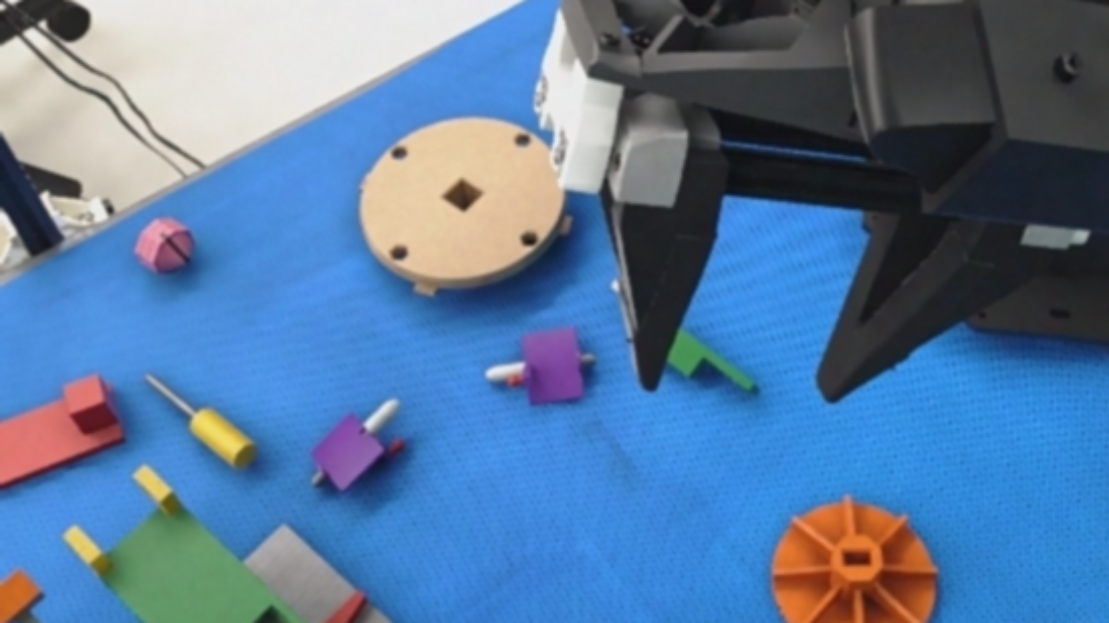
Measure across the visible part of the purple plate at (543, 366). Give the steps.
Real span ≈ 5.8 cm
Edge pixels: (485, 376), (596, 359)
Span in the image = √((596 - 485)² + (376 - 359)²) = 112 px
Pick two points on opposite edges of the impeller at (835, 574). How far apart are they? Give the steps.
Real span ≈ 7.5 cm
Edge pixels: (774, 554), (931, 606)
Span in the image = √((931 - 774)² + (606 - 554)²) = 165 px
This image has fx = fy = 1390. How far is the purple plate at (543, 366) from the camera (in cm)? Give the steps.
Distance from the camera = focal length × real span / span in the image = 1390 × 5.8 / 112 = 72.0 cm
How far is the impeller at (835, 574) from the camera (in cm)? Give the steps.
Distance from the camera = focal length × real span / span in the image = 1390 × 7.5 / 165 = 63.2 cm
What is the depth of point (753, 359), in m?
0.730
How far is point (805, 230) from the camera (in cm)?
78.1
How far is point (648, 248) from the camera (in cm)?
34.1
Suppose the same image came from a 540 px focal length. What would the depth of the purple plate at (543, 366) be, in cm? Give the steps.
Distance from the camera = focal length × real span / span in the image = 540 × 5.8 / 112 = 28.0 cm
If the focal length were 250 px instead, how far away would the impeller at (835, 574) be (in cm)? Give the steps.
Distance from the camera = focal length × real span / span in the image = 250 × 7.5 / 165 = 11.4 cm
